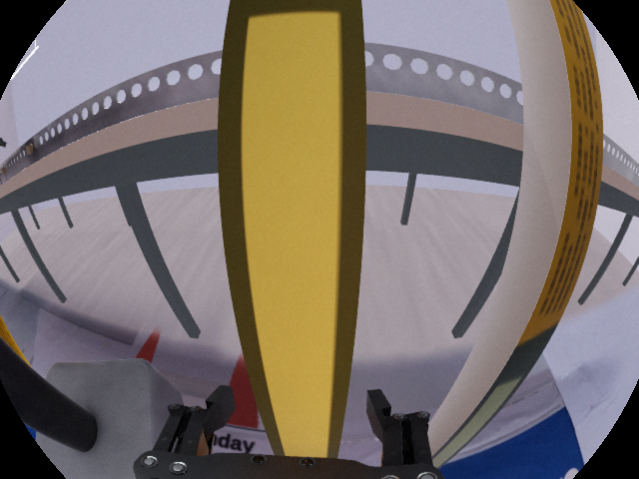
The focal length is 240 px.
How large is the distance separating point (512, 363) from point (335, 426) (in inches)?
5.26

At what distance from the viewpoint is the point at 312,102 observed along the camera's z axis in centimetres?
6.8

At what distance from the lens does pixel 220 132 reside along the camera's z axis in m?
0.07

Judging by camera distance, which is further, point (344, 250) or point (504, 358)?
point (504, 358)

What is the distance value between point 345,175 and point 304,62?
41 millimetres

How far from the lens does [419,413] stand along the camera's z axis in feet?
0.25

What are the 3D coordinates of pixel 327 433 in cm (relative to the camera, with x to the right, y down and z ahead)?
(0.5, 12.3, 11.7)

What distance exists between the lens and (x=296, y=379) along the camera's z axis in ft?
0.33

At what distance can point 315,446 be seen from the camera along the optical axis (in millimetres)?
123

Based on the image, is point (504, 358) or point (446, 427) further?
point (446, 427)

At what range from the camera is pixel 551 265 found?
0.301ft

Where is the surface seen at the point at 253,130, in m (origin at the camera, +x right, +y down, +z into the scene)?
(-0.021, -0.035, 0.070)

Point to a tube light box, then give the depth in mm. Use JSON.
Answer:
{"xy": [302, 118], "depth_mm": 69}

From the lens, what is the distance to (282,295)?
0.09 metres

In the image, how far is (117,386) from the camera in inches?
14.79

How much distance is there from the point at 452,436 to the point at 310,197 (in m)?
0.27

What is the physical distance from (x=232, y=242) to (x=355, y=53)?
78mm
